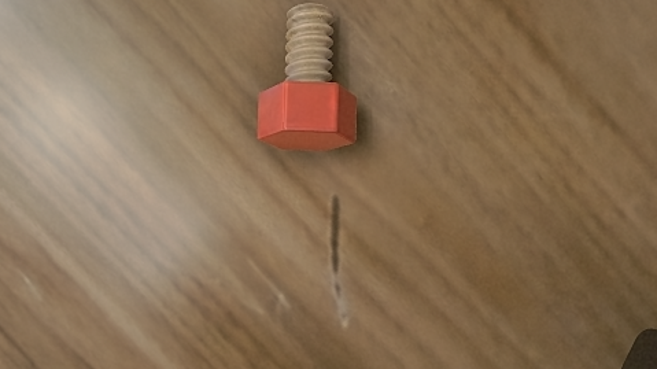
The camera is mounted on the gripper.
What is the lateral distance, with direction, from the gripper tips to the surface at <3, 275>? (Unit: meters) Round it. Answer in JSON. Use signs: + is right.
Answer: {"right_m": -0.07}
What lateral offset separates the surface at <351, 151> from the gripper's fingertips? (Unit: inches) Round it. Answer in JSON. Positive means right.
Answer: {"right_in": 1}
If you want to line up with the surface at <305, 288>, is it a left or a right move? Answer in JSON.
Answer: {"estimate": "right"}
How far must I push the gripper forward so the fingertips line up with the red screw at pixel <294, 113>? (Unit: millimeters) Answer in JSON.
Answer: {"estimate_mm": 89}
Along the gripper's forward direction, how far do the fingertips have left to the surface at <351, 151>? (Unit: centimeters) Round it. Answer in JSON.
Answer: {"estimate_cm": 11}
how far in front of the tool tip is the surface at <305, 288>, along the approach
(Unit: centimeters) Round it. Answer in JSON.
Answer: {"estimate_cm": 9}
